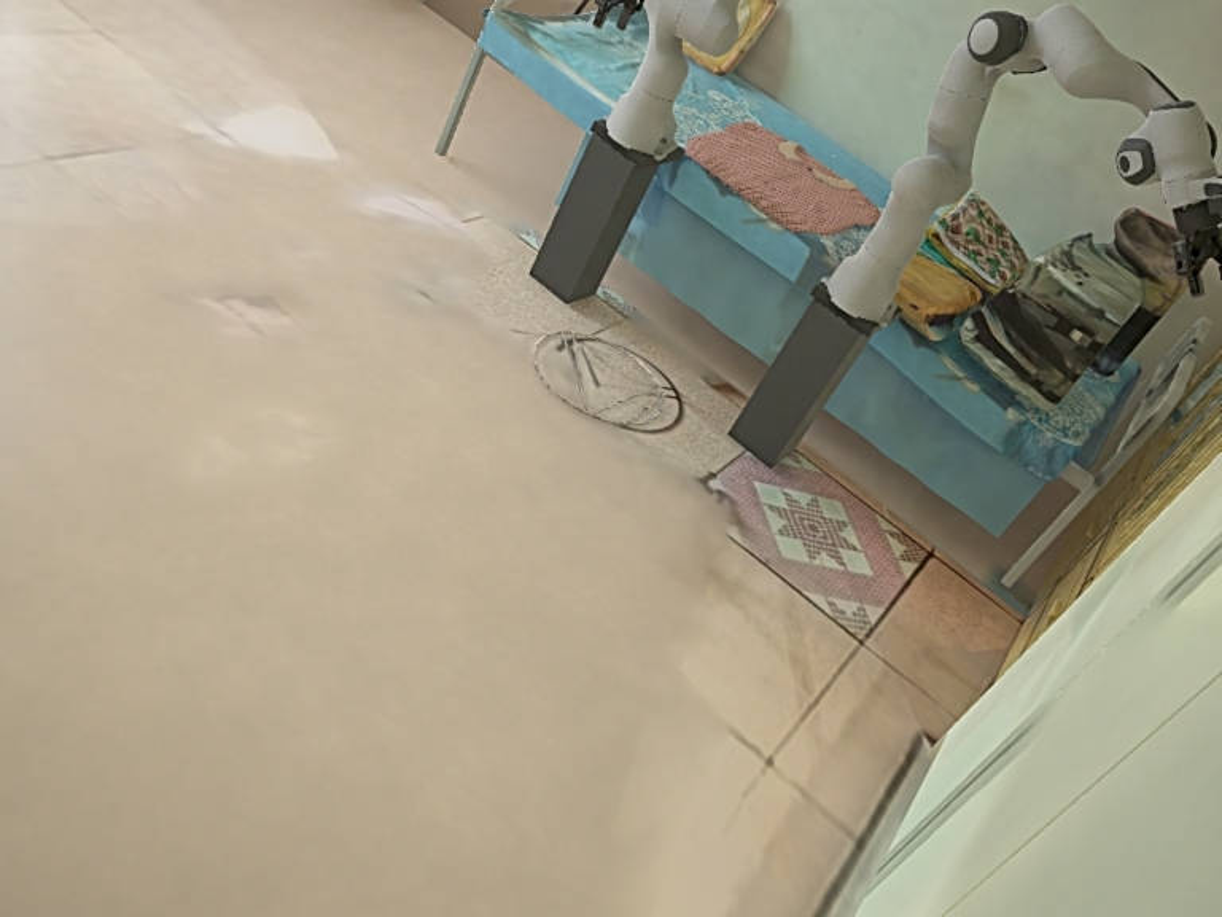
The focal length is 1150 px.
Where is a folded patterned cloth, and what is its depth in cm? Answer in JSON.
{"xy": [972, 250], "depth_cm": 311.1}
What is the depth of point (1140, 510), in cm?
248.7
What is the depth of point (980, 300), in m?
3.10
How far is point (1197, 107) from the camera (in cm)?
199.8
